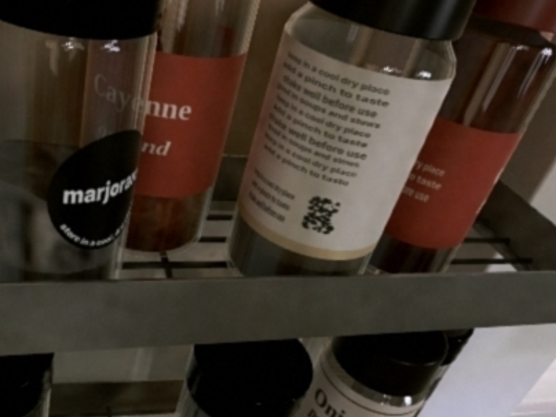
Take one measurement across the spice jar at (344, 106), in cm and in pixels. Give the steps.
Real size ≈ 4.3 cm
Edge pixels: (269, 82), (426, 134)
Apparent size = sqrt((426 - 269)^2 + (134 - 82)^2) = 165 px
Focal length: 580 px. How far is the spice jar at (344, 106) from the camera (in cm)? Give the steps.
Depth = focal length * real size / apparent size = 580 * 4.3 / 165 = 15.1 cm
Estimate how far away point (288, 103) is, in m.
0.151
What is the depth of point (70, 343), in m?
0.157
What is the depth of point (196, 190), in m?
0.176
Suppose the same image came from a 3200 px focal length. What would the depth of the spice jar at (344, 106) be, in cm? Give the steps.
Depth = focal length * real size / apparent size = 3200 * 4.3 / 165 = 83.4 cm
